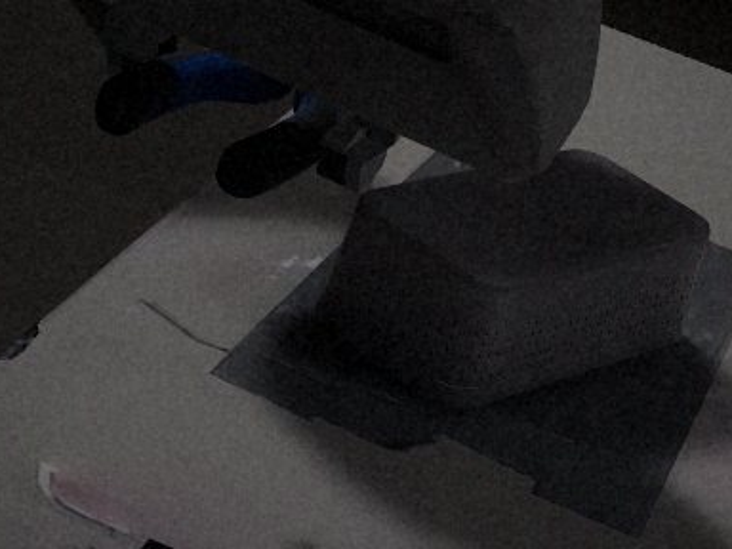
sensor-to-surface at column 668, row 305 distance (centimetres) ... 102.5
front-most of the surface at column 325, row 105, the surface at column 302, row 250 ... surface at column 325, row 105
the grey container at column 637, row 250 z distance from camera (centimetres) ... 98.5
